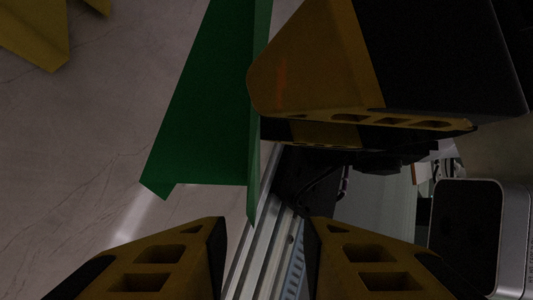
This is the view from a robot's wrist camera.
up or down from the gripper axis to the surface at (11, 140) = down
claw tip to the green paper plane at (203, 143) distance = 2.4 in
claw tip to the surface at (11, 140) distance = 7.5 in
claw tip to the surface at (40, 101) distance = 7.8 in
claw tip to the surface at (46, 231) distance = 7.1 in
